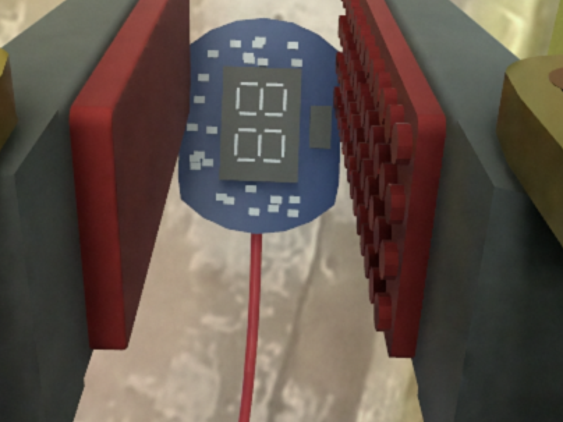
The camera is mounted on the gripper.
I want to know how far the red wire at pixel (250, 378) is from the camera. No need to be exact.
About 5 inches
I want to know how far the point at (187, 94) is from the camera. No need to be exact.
About 4 inches
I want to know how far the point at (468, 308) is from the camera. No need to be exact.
About 2 inches
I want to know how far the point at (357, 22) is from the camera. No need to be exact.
About 3 inches
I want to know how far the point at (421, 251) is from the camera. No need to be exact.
About 2 inches
